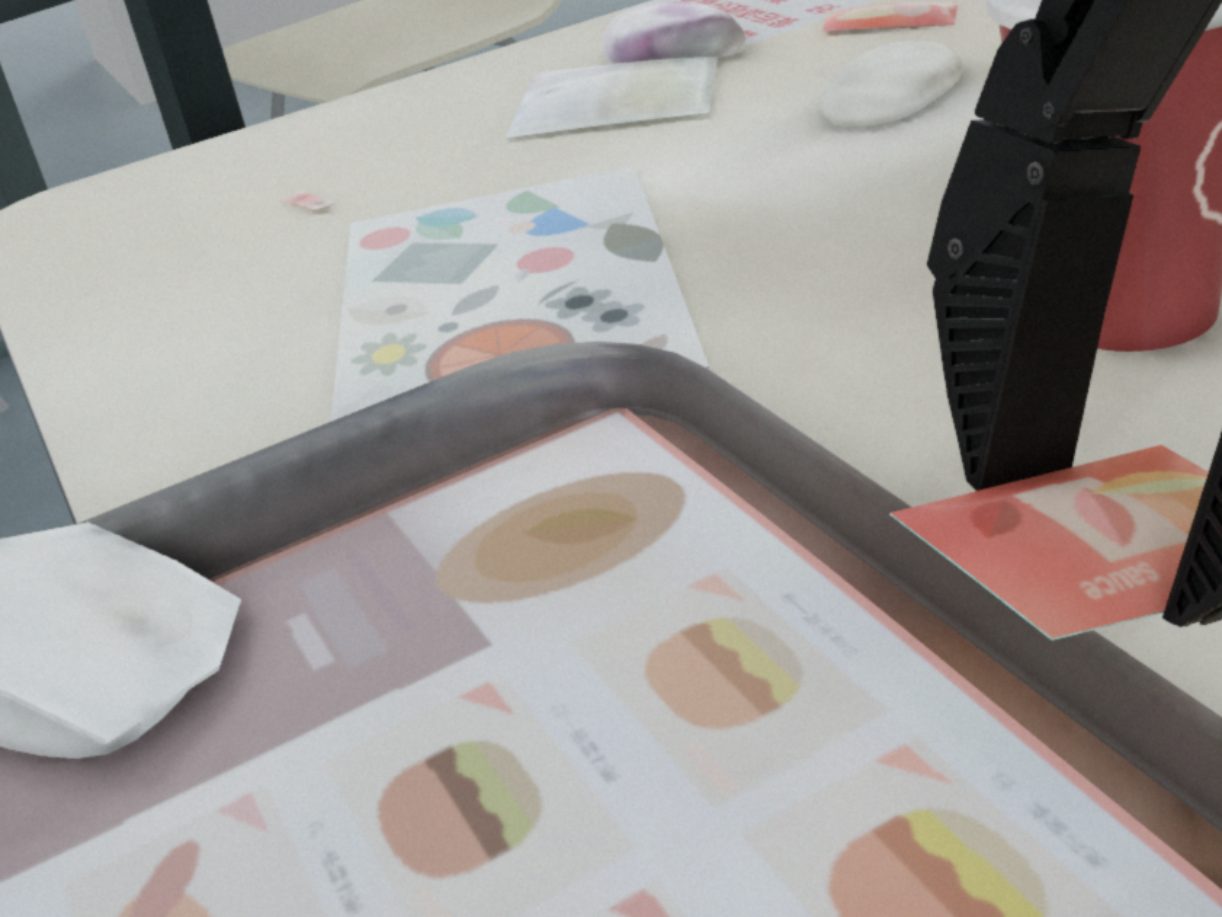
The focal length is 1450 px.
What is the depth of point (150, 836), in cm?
36.4
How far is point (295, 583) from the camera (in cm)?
45.0
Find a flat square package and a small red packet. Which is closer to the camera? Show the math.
Flat square package: at (635, 102), depth ≈ 79.4 cm
Small red packet: at (1093, 557), depth ≈ 27.6 cm
Depths: 27.6 < 79.4
Closer to the camera: small red packet
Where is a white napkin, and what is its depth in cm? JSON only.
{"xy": [79, 661], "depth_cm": 39.5}
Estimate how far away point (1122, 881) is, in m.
0.308
